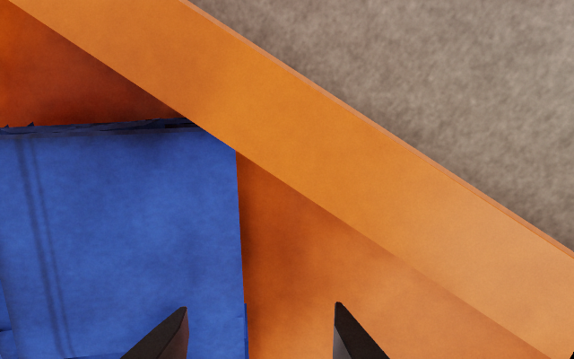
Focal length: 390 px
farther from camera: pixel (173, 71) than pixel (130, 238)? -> no
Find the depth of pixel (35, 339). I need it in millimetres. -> approx. 137 mm
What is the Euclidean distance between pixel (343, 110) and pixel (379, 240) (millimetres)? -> approx. 31 mm
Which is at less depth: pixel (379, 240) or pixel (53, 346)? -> pixel (379, 240)
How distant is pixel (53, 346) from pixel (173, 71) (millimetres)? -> approx. 112 mm
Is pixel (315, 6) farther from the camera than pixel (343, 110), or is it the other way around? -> pixel (315, 6)
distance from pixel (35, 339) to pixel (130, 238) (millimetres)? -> approx. 50 mm
